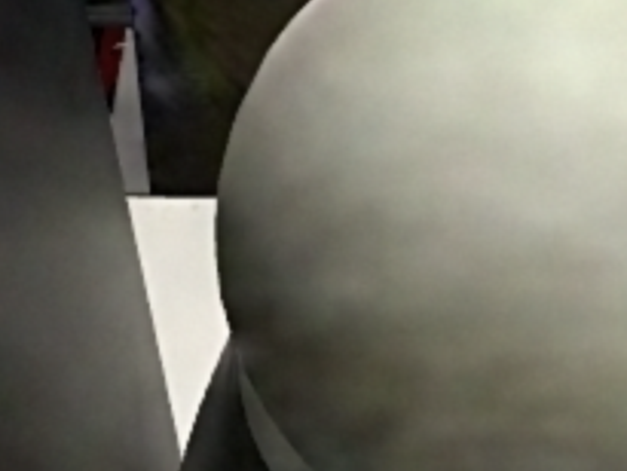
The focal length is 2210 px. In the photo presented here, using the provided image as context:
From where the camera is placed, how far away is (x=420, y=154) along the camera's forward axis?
1.861ft

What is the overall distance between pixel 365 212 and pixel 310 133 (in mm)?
31

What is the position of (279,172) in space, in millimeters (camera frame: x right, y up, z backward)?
(-9, 17, -597)

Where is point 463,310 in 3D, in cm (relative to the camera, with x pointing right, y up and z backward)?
(3.8, -1.9, -56.3)

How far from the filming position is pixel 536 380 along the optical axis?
1.850ft

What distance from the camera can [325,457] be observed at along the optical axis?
61.6cm

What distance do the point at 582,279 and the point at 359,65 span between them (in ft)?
0.28

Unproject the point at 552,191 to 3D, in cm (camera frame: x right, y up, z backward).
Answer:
(6.0, 1.1, -55.6)

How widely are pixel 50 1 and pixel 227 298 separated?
10.9 centimetres

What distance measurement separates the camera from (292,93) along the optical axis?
603 millimetres

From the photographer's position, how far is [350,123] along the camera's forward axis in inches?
22.87

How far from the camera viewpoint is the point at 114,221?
77.0 cm

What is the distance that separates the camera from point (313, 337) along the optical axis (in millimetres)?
591

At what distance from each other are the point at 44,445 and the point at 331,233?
6.11 inches

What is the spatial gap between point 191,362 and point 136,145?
0.78 m

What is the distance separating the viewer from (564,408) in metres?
0.57

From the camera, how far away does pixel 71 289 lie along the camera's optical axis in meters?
0.71
